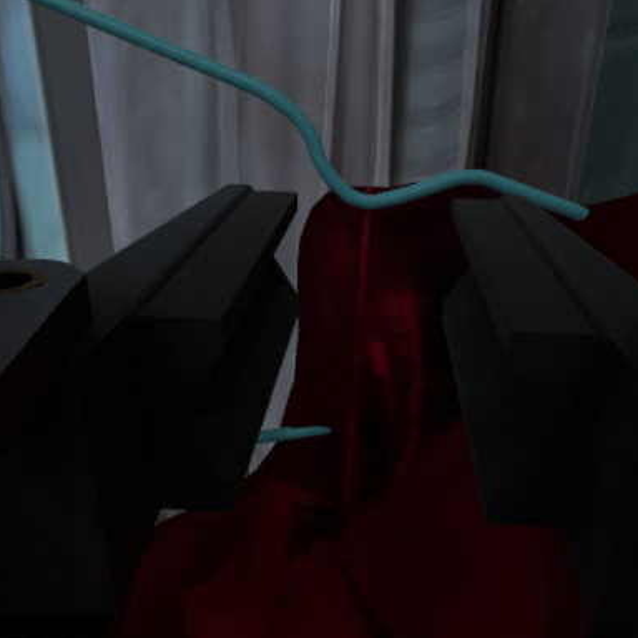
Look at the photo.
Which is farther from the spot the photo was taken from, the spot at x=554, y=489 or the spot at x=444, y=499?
the spot at x=444, y=499

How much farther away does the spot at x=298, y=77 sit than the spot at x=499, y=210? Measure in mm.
232 millimeters

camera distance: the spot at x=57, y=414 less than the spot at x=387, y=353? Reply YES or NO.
YES

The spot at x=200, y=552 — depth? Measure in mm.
144 millimeters

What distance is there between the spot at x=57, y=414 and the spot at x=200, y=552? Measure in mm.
108 millimeters

